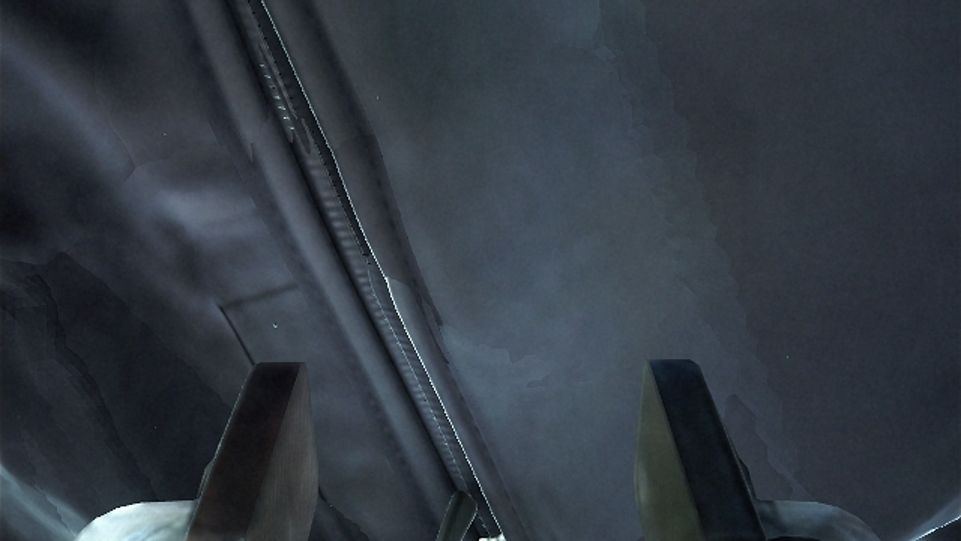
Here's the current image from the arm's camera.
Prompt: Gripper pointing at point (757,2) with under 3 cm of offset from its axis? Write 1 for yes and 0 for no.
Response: 0

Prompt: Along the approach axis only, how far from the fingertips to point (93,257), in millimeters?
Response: 44

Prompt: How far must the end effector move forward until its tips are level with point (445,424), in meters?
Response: 0.052

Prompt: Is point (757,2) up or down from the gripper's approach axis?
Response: up

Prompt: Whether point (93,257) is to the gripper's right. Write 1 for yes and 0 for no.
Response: 0

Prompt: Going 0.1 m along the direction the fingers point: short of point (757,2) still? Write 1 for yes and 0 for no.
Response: 0

